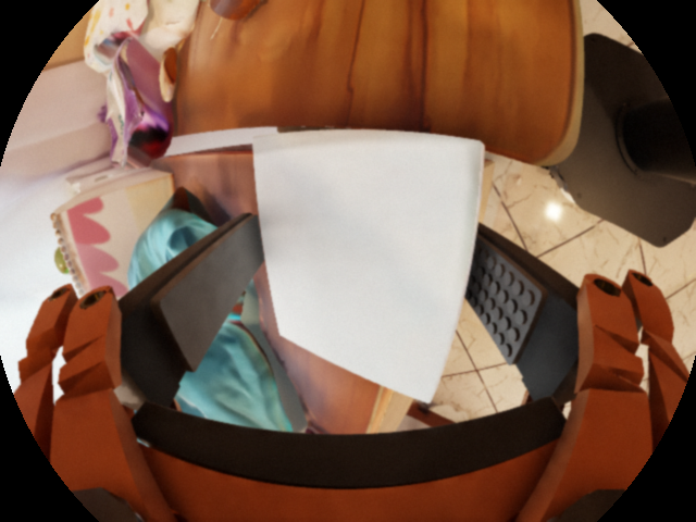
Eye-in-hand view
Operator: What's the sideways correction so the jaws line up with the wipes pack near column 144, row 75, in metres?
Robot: Best guess: 0.187 m to the left.
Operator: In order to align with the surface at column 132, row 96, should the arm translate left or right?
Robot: Left, that's it.
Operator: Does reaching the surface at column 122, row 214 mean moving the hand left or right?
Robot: Left!
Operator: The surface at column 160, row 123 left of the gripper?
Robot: Yes
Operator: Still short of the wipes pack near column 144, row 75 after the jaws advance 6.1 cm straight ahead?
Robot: Yes
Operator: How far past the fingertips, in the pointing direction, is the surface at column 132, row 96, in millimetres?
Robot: The surface at column 132, row 96: 64 mm.
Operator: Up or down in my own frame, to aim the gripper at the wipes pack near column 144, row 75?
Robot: Go up.
